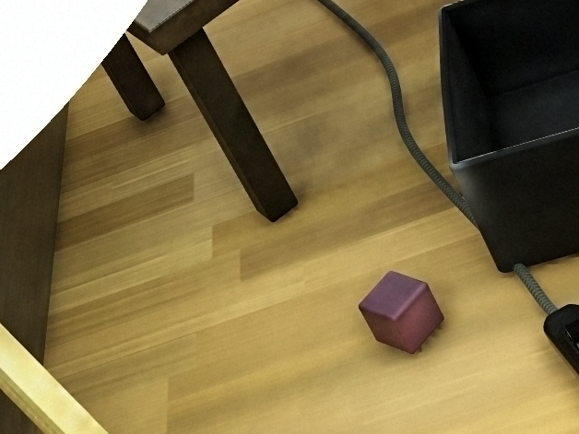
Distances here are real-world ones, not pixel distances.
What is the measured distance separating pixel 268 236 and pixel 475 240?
124 mm

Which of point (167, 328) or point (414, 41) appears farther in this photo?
point (414, 41)

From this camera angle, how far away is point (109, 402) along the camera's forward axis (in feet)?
2.993

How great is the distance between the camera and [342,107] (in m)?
1.019

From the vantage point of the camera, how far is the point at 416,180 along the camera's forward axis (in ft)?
3.094

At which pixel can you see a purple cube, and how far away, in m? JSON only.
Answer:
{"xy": [395, 325], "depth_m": 0.834}

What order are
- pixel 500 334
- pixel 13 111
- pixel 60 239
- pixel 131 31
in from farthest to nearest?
pixel 60 239, pixel 131 31, pixel 500 334, pixel 13 111

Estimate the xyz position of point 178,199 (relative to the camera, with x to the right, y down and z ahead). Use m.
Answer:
(-0.062, -0.010, 1.018)

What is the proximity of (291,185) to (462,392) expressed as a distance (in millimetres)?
209

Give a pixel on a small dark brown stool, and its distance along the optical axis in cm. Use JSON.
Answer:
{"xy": [158, 28], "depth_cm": 87.1}

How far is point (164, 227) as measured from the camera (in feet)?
3.295

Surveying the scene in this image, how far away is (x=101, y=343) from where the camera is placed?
37.41 inches

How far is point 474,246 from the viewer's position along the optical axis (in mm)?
886

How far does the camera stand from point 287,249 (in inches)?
37.19

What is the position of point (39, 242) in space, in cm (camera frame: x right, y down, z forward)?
(-14.0, 1.4, 101.2)

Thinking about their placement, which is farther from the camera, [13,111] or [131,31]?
[131,31]

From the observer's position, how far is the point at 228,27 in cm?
113.4

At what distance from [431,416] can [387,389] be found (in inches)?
1.26

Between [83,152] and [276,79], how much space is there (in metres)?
0.127
